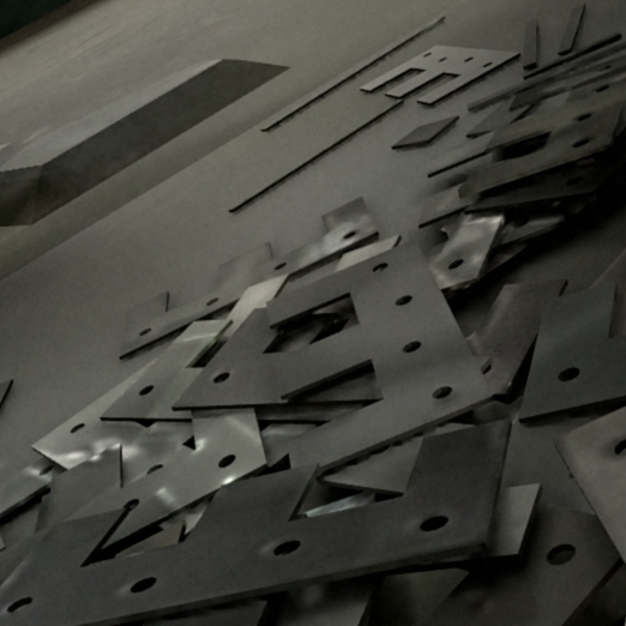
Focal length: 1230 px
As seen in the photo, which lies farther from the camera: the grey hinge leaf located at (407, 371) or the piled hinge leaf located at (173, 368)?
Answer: piled hinge leaf
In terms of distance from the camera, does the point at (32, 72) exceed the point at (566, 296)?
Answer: yes
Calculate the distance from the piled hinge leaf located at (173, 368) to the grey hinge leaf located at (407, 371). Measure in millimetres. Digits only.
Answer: 102
